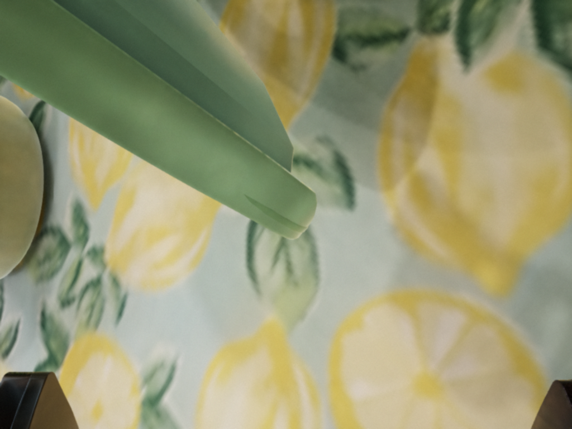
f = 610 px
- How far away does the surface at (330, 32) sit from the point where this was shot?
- 24.2 centimetres
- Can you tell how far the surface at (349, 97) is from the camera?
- 23.3 centimetres
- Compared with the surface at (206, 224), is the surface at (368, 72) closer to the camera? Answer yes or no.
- yes
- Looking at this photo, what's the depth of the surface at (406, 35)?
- 21.9 centimetres
